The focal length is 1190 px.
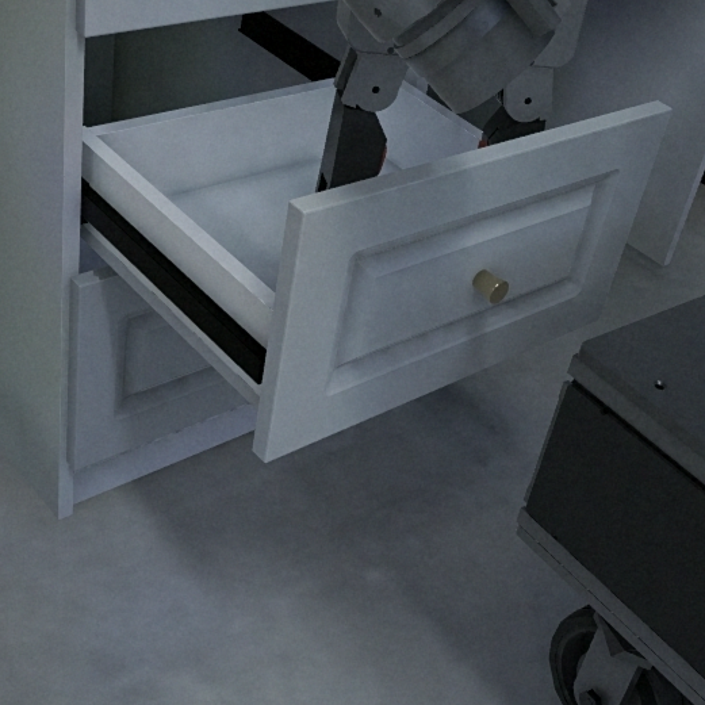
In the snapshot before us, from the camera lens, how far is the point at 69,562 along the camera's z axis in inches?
45.24

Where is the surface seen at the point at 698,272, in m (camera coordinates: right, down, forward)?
(0.521, -0.120, 1.785)

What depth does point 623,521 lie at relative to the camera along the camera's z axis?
82.9 centimetres

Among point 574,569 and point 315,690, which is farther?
point 315,690

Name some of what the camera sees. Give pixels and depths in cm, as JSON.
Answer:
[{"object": "open white desk drawer", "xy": [495, 284], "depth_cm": 89.7}]

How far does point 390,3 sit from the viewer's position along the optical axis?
2.015 ft

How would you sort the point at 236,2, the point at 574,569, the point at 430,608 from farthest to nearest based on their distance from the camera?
the point at 430,608, the point at 236,2, the point at 574,569

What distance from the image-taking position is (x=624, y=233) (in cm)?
102.8

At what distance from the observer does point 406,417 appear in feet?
4.602

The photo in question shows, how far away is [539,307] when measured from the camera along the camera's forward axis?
1.008 metres

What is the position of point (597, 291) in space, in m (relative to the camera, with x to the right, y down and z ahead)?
(0.218, -0.054, 1.057)

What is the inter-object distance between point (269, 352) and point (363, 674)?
16.19 inches

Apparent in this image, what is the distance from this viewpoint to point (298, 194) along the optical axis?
1.119 metres

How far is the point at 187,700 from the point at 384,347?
0.384 metres

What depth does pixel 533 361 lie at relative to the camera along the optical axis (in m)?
1.533

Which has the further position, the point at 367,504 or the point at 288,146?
the point at 367,504

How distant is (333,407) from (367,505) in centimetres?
40.8

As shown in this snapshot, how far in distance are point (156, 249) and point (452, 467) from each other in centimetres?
53.6
